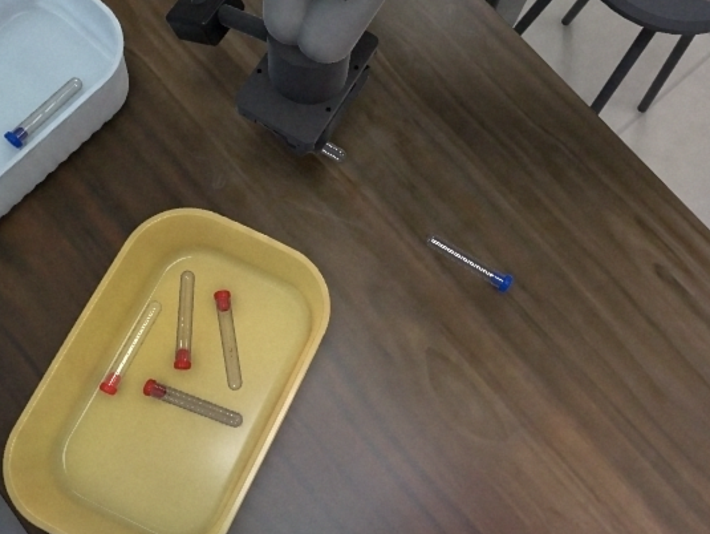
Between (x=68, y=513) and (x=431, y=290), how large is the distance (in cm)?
32.7

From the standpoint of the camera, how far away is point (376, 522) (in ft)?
1.63

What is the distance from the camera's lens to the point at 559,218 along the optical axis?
22.81 inches

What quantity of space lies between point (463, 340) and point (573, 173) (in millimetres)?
189

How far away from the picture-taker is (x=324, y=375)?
524 mm

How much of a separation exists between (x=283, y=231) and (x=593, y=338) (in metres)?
0.28

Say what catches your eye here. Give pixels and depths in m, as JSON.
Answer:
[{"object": "yellow storage box", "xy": [65, 446], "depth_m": 0.490}, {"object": "blue capped test tube", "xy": [461, 257], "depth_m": 0.549}, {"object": "red capped test tube", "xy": [121, 369], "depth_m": 0.498}]

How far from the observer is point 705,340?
1.838ft

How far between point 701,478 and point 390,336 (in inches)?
10.91

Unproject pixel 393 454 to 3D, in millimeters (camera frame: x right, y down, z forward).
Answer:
(31, 150, 512)

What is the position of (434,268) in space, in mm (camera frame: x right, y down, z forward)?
(68, 2, 557)

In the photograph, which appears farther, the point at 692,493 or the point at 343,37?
the point at 692,493

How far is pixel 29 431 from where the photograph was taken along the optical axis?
444 millimetres

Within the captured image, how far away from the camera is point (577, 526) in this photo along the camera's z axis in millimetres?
510

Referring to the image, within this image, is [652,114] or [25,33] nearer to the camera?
[25,33]

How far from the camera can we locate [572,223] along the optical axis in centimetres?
57.9

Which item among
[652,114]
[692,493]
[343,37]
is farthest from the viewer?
[652,114]

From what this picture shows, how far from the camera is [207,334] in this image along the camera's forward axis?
52.3cm
